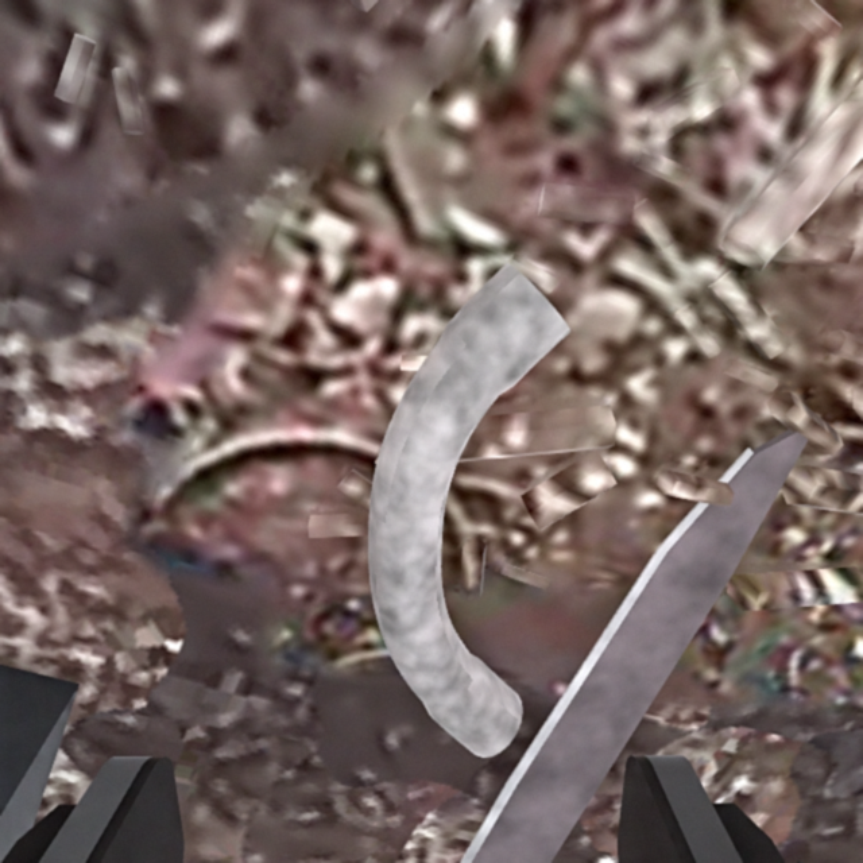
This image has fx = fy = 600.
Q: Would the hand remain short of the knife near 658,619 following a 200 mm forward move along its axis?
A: nope
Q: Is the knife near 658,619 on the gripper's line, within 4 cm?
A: nope
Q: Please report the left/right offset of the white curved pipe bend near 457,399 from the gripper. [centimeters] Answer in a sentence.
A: To be in line with the white curved pipe bend near 457,399, the fingertips should slide 1.1 cm right.
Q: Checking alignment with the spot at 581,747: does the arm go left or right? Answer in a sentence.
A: The spot at 581,747 is positioned to the gripper's right.
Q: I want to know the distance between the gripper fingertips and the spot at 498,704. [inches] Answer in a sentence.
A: The spot at 498,704 sits 4.0 in from the gripper's fingertips.
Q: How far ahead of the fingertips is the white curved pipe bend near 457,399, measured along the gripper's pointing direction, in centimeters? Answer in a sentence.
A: The axial distance from the jaws to the white curved pipe bend near 457,399 is 7.2 cm.
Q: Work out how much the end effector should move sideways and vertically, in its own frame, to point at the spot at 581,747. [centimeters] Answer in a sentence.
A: To center the spot at 581,747 on the tool axis, the gripper moves 5.4 cm right and 8.2 cm down.
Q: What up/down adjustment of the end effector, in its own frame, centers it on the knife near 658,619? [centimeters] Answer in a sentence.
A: The up/down offset of the knife near 658,619 from the tool axis, in gripper coordinates, is 3.5 cm down.
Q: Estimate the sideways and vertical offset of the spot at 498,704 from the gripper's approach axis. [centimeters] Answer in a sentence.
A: The alignment correction needed for the spot at 498,704 in the tool frame is 2.4 cm right and 5.4 cm down.
